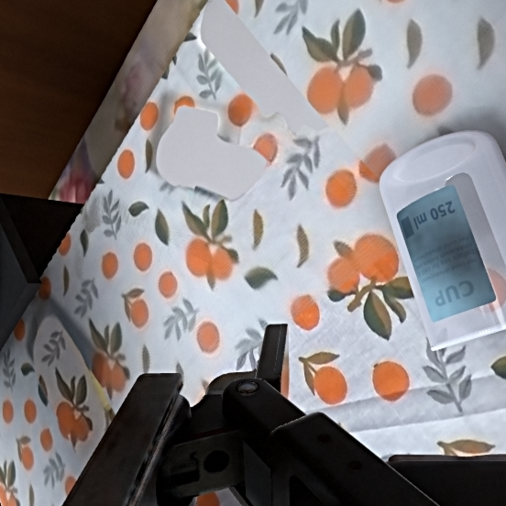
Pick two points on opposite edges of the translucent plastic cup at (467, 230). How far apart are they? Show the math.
Physical span ~ 7.9 cm
Edges: (437, 137), (500, 330)
Span in pixels = sqrt((500 - 437)**2 + (330 - 137)**2) = 203 px
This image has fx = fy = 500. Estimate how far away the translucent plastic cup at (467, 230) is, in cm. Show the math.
Distance from the camera = focal length * physical span / span in pixels = 500 * 7.9 / 203 = 19.5 cm
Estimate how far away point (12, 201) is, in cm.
55.3
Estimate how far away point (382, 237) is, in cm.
27.0
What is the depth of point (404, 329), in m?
0.262
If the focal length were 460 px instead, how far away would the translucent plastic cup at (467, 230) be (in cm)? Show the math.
Distance from the camera = focal length * physical span / span in pixels = 460 * 7.9 / 203 = 17.9 cm
